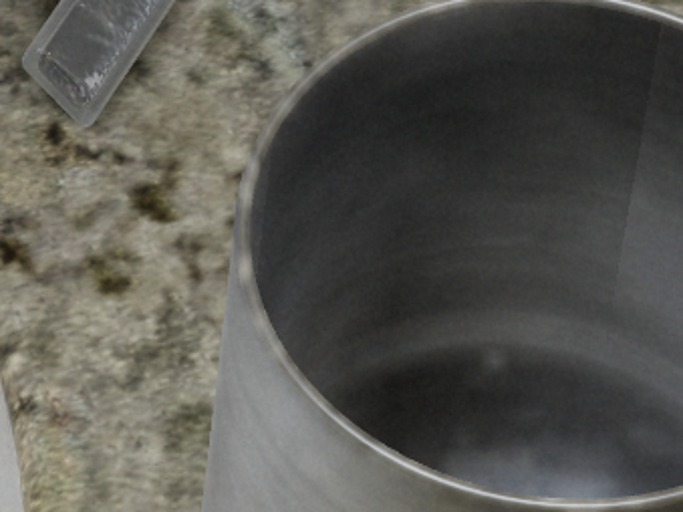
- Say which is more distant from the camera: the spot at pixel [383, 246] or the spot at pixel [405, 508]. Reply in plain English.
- The spot at pixel [383, 246] is further.
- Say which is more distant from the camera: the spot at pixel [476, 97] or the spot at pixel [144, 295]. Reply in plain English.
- The spot at pixel [144, 295] is further.
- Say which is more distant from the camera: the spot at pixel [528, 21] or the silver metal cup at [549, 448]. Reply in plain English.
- The silver metal cup at [549, 448] is further.
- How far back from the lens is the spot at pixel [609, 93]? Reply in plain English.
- Close to 45 centimetres.
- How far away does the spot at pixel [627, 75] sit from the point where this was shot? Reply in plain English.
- Estimated at 44 centimetres.
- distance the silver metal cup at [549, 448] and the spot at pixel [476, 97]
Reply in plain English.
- It comes to 8 centimetres.
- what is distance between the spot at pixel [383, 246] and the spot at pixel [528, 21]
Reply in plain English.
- ~5 centimetres
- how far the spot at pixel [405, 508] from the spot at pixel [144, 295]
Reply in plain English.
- That's roughly 15 centimetres.
